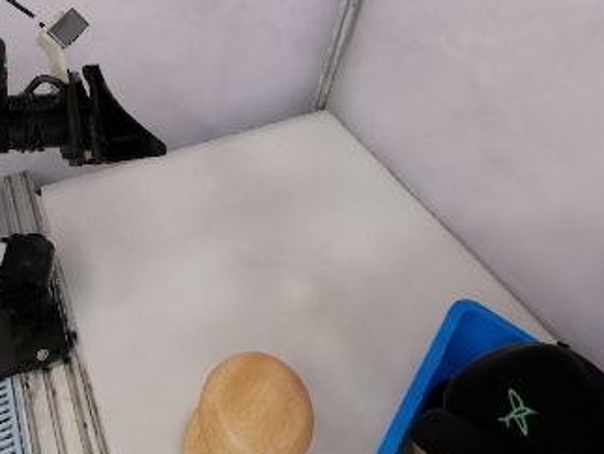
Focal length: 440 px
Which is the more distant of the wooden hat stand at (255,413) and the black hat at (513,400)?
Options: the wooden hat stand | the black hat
the black hat
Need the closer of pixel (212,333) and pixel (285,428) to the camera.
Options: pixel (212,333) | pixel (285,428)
pixel (285,428)
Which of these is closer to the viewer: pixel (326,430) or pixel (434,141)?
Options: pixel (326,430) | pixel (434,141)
pixel (326,430)
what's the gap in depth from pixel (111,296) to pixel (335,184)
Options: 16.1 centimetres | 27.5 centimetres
27.5 centimetres
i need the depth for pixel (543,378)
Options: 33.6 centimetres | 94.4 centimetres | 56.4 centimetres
56.4 centimetres
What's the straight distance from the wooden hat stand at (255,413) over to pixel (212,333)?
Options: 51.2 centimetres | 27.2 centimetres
27.2 centimetres
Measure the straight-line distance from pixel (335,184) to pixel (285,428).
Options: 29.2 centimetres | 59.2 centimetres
59.2 centimetres
